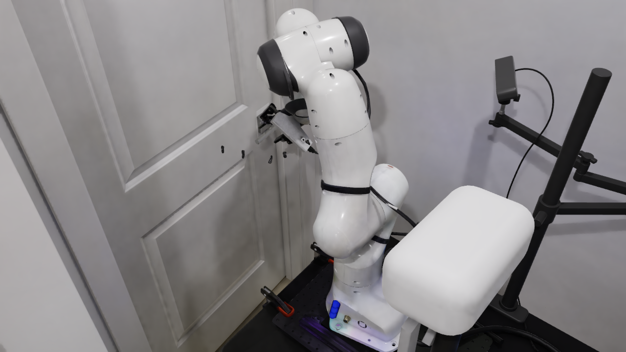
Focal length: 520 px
Find the depth of the spot at pixel (176, 308). 1.79 m
Find the depth of the white rounded box located at (470, 219). 0.54 m
Find the depth of the spot at pixel (499, 318). 1.32 m
Find the depth of the spot at pixel (568, 250). 1.59 m
